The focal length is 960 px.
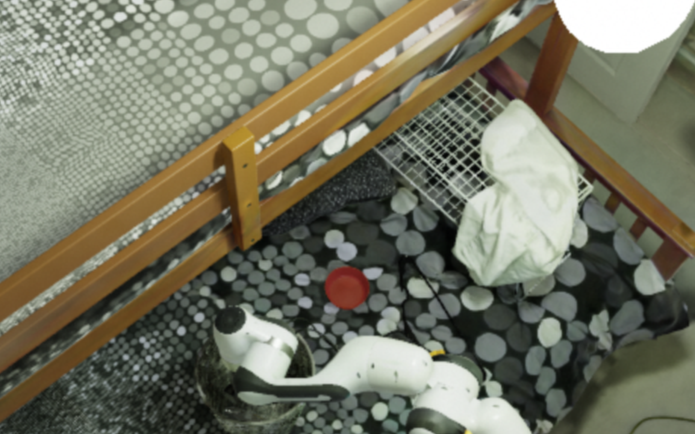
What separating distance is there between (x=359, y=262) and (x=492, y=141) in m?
0.530

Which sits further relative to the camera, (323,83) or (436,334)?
(436,334)

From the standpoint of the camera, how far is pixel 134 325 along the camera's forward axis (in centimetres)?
250.8

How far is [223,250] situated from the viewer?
6.298 ft

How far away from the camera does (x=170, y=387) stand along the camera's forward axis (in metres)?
2.469

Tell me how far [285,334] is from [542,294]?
0.919m

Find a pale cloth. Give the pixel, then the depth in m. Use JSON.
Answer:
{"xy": [541, 203], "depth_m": 2.281}

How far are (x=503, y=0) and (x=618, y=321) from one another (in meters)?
1.139

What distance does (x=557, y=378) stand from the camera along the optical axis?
263.3cm

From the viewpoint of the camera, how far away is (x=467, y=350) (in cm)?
252.8

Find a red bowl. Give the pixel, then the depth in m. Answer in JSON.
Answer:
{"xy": [353, 289], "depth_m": 2.623}

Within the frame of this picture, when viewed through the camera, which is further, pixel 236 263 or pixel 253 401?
pixel 236 263

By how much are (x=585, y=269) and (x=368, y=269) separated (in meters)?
0.604

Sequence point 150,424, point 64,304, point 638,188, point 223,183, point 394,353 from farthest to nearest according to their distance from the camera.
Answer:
point 638,188 > point 150,424 > point 394,353 > point 223,183 > point 64,304

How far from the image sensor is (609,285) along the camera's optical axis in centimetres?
266.4

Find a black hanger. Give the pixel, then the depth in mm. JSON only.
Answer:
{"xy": [406, 325], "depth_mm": 2552}

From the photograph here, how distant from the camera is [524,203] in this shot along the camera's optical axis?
2.306 meters

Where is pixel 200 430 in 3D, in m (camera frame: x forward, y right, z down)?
(2.419, -0.375, 0.544)

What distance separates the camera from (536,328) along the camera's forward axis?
8.474 ft

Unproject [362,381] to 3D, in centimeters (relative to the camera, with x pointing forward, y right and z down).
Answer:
(186.9, 3.0, 32.5)
